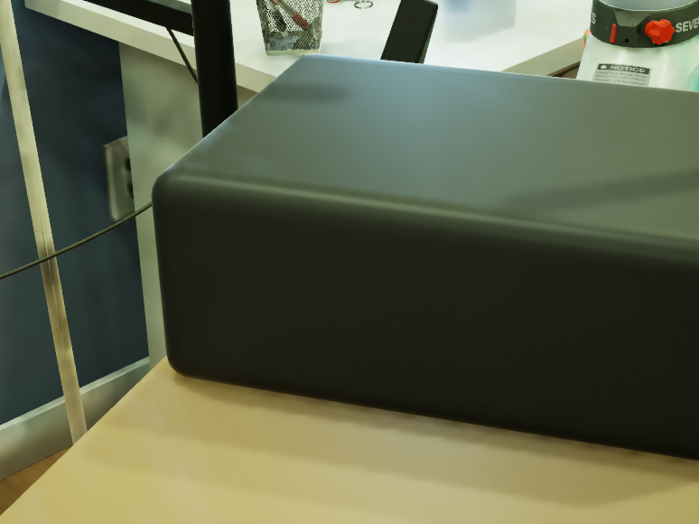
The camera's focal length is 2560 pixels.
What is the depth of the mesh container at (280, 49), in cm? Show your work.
True span ≈ 8.4 cm
Edges: (256, 5), (323, 2)
Span in pixels = √((323 − 256)² + (5 − 2)²) = 67 px
Depth = focal length × true span / span in pixels = 2560 × 8.4 / 67 = 321.0 cm
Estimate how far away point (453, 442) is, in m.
2.243
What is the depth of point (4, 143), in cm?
365.2
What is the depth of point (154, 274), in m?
3.658
